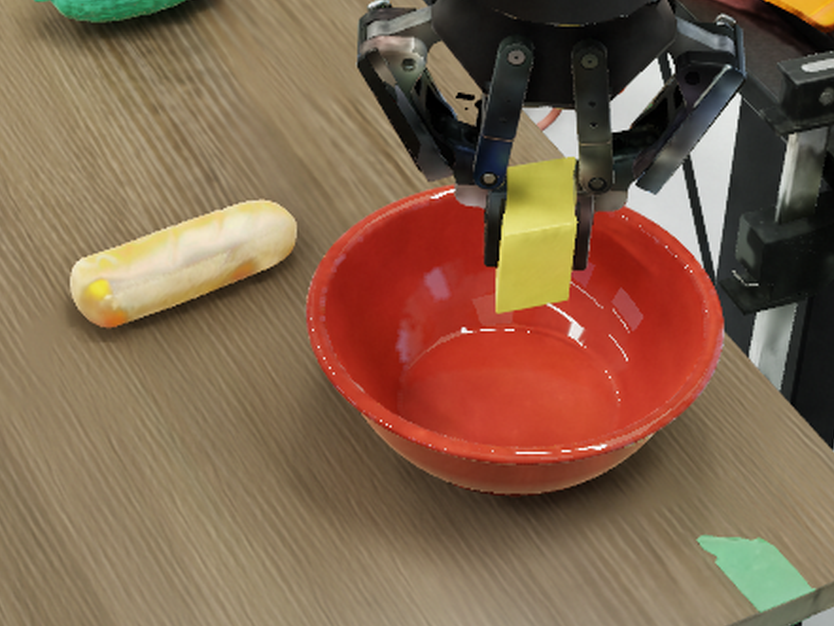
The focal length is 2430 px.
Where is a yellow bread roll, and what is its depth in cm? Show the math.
Pixel: (144, 273)
Edge pixels: (73, 302), (294, 221)
Span in the image = sqrt((294 - 73)^2 + (302 - 221)^2) = 235 px
Real span: about 9.9 cm
Depth = focal length * real span / span in the image = 2430 * 9.9 / 235 = 102.4 cm
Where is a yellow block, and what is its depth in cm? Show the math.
Pixel: (532, 267)
Edge pixels: (530, 308), (545, 161)
Span in the image = sqrt((545 - 530)^2 + (308 - 161)^2) = 148 px
Real span: about 5.5 cm
Depth = focal length * real span / span in the image = 2430 * 5.5 / 148 = 90.3 cm
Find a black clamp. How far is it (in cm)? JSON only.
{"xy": [793, 235], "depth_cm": 104.3}
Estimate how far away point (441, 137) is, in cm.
85.9
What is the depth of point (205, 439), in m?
0.940
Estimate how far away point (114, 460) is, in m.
0.929
